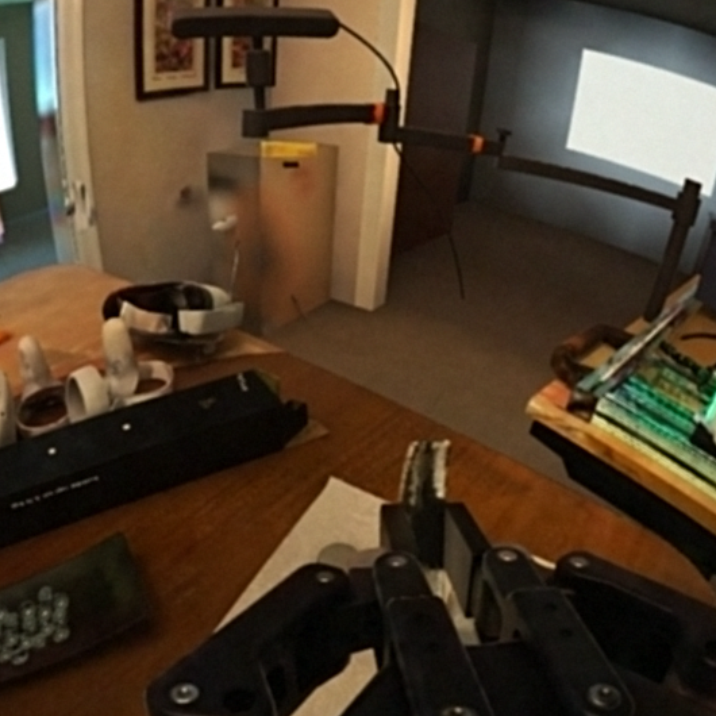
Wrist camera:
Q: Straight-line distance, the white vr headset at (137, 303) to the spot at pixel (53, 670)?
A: Around 23.1 inches
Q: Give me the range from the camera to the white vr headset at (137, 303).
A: Around 30.8 inches
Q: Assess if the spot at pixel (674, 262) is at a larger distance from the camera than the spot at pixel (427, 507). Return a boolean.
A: True
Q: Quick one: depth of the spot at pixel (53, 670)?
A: Around 12.5 inches
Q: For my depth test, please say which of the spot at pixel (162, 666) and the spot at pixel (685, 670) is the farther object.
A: The spot at pixel (162, 666)
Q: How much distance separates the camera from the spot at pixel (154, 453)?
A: Around 19.2 inches
